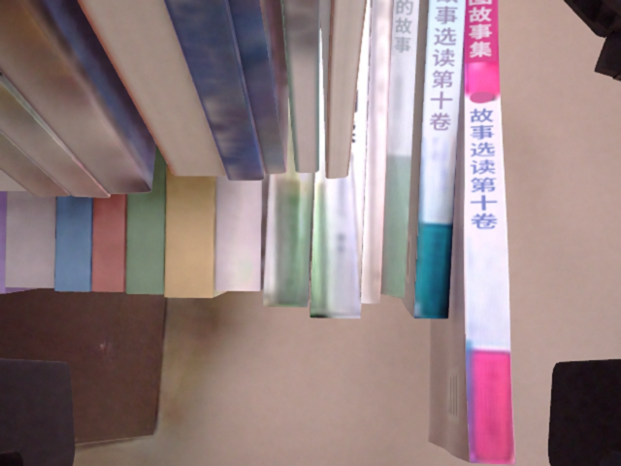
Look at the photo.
I'd like the distance from the camera to the language textbook at <346, 21>.
(a) 3.9 centimeters
(b) 19.1 centimeters
(c) 11.3 centimeters
(d) 6.7 centimeters
c
camera to the upright book at <72, 246> distance pls
(a) 13.5 centimeters
(b) 56.6 centimeters
(c) 27.7 centimeters
c
Pixel <117, 349> — depth?
(a) 22.6 centimeters
(b) 49.5 centimeters
(c) 33.4 centimeters
(d) 73.2 centimeters
d
Looking at this photo, what's the depth of pixel <282, 215>?
(a) 2.9 centimeters
(b) 6.2 centimeters
(c) 13.0 centimeters
(d) 27.5 centimeters
d
I need to know: is pixel <462, 19> nearer the camera than pixel <154, 309> is?
(a) No
(b) Yes
b
in the picture how much farther away pixel <235, 202> is than pixel <191, 138>
(a) 12.4 centimeters
(b) 20.4 centimeters
(c) 7.5 centimeters
a
